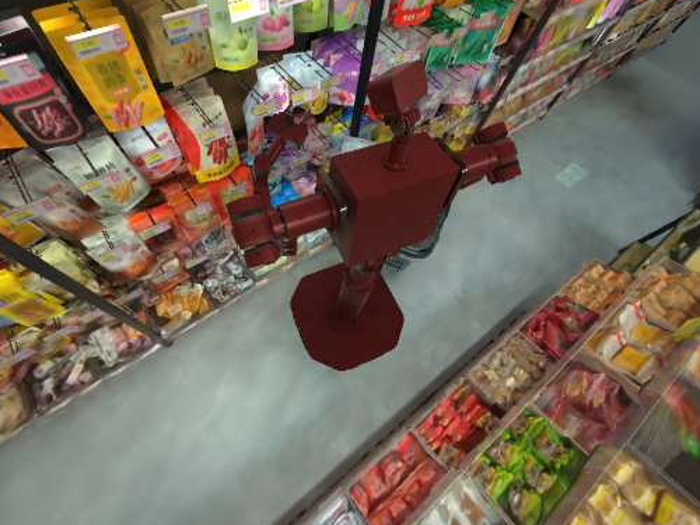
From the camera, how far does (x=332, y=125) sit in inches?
60.60

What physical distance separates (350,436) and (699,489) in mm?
1245

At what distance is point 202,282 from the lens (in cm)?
175.5

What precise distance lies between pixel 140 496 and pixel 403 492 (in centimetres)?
127.4

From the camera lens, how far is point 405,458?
3.748 feet

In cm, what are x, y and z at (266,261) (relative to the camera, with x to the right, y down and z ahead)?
(-20.2, -0.3, 74.8)

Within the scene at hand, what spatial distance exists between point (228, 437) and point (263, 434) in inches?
7.01

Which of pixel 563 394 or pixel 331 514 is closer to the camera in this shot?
pixel 331 514

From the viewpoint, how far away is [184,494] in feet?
4.826

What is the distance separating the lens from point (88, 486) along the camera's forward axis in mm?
1425

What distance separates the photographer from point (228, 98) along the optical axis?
1.234 meters

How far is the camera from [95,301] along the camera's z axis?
3.577 ft

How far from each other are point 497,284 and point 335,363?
50.12 inches

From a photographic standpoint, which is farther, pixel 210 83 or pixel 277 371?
pixel 277 371

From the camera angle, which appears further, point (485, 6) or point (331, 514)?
point (485, 6)

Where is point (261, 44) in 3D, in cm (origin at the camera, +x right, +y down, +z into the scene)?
(-28.3, -68.4, 97.6)

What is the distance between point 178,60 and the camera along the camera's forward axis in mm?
837
